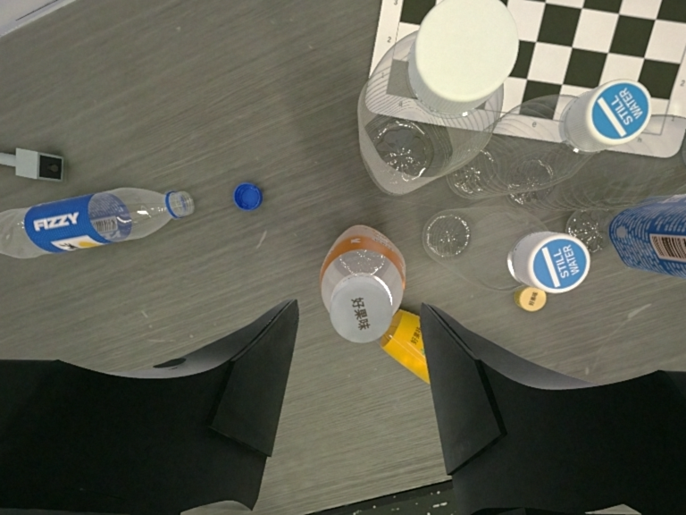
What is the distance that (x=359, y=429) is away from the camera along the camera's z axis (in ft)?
1.286

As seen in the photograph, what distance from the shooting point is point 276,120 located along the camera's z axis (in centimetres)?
34.6

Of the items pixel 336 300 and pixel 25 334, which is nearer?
pixel 336 300

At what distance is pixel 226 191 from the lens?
0.362 meters

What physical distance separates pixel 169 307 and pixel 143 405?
0.390 m

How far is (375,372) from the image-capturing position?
0.380 meters

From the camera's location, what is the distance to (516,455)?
63 millimetres

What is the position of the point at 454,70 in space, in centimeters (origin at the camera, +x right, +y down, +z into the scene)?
(4.5, -7.5, 12.2)

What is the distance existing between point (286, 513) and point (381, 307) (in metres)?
0.442

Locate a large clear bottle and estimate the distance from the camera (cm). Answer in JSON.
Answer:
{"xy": [417, 140], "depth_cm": 16.3}

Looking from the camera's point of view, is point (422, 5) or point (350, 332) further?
point (422, 5)

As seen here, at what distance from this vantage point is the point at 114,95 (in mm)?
355

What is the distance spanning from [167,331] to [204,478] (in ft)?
1.247

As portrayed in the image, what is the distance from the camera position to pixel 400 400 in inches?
15.05

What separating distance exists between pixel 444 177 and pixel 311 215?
159 mm

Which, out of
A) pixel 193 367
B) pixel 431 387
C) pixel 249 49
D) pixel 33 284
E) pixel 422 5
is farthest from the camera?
pixel 33 284

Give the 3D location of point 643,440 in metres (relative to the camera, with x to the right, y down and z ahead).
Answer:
(0.034, 0.021, 0.034)

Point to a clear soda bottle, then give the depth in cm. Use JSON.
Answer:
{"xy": [143, 206], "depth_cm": 32.0}

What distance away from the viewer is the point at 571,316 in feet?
1.159
